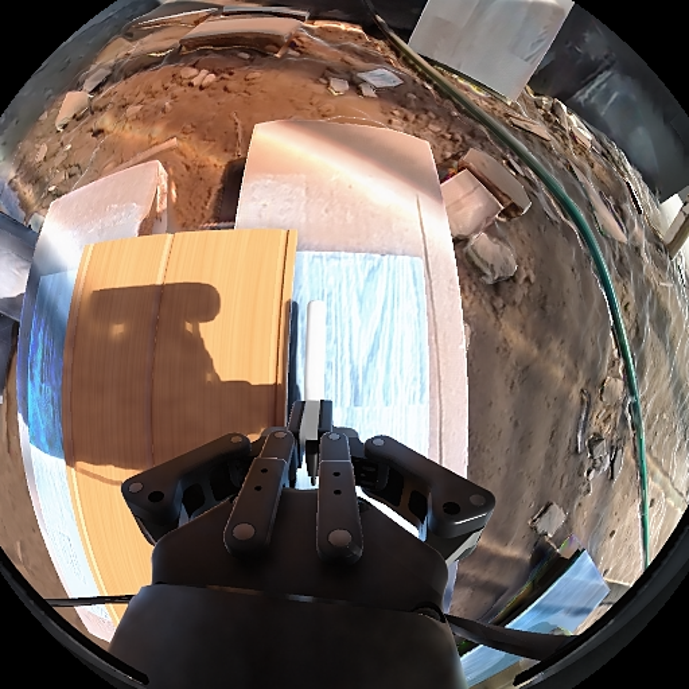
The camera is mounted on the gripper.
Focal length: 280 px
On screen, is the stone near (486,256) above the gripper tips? yes
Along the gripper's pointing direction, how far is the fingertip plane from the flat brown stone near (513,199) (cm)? approx. 18.1 centimeters
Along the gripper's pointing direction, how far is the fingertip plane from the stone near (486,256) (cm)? approx. 17.0 centimeters
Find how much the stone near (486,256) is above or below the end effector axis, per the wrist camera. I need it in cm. up 11.2 centimeters
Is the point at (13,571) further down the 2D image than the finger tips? yes
